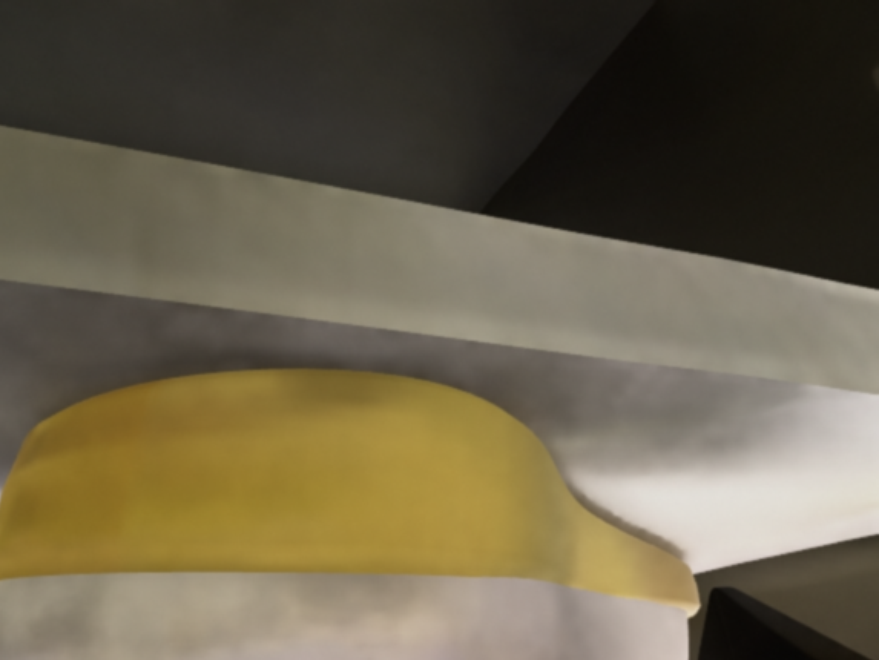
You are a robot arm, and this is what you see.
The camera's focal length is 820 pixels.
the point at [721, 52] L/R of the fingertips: right
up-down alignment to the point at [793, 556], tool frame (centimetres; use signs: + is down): 5.2
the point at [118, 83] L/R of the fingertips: left
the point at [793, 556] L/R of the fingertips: right
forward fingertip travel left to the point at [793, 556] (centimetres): 8.6
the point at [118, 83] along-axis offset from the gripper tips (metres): 0.256
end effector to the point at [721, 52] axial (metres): 0.188
